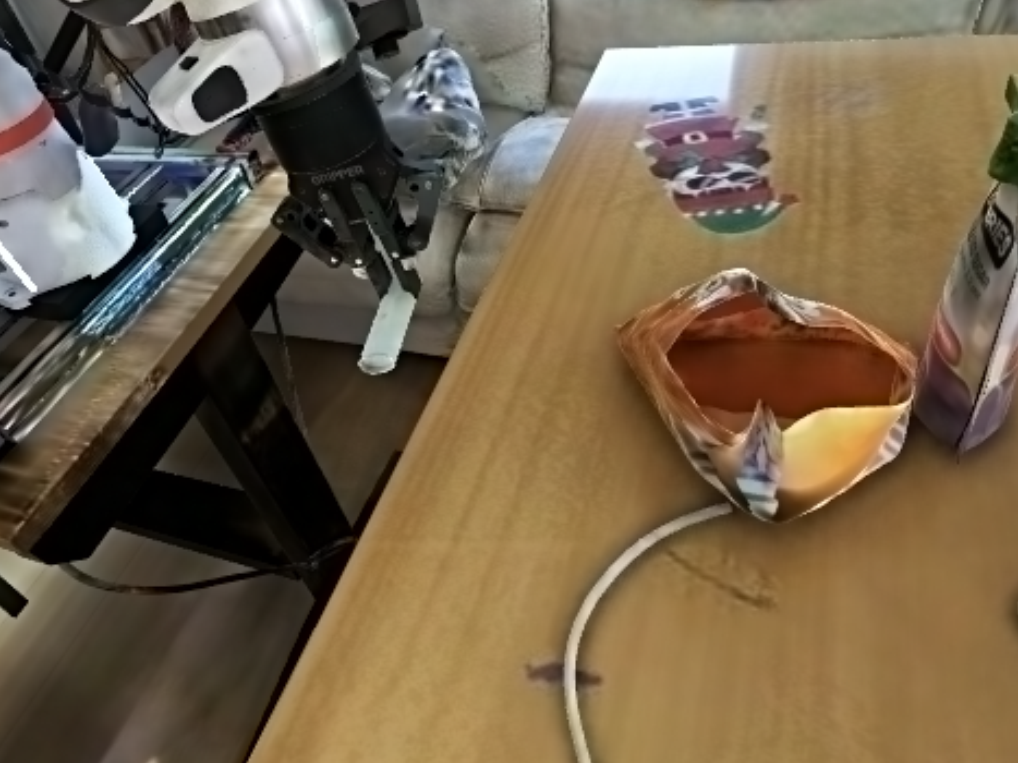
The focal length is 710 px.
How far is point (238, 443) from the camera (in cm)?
88.4
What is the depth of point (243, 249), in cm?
83.2
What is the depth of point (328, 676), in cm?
27.1
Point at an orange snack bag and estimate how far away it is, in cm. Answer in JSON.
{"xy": [803, 393], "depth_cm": 31.9}
